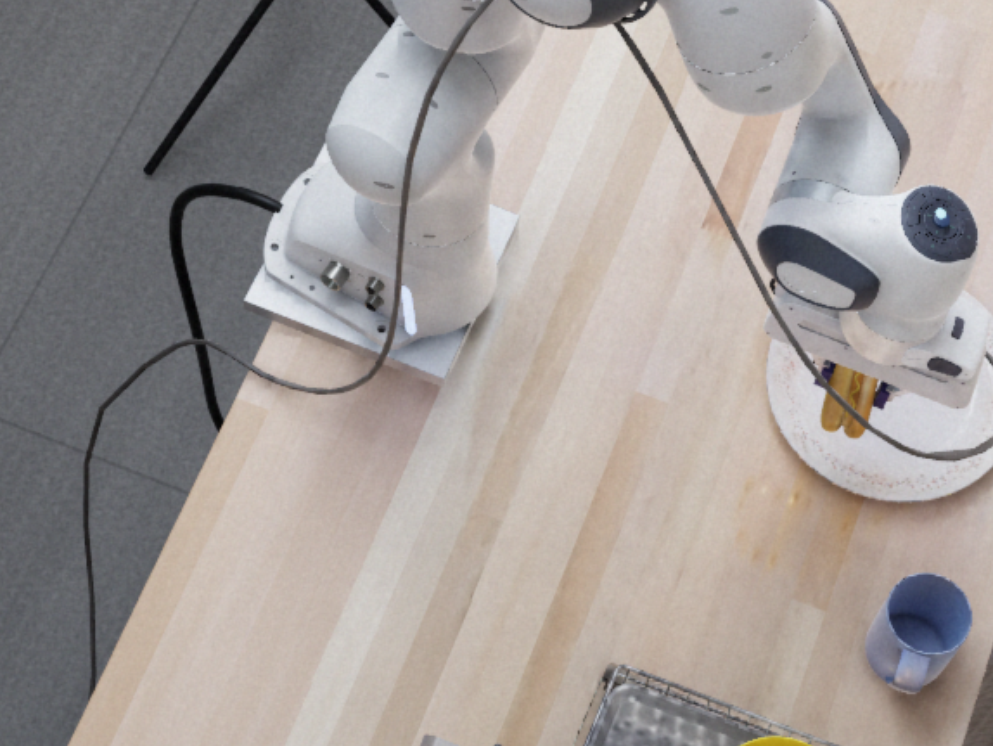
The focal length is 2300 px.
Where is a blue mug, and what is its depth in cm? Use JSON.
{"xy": [917, 630], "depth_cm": 220.5}
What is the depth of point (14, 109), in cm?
313.6
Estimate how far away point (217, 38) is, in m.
3.229
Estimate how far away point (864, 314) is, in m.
1.976
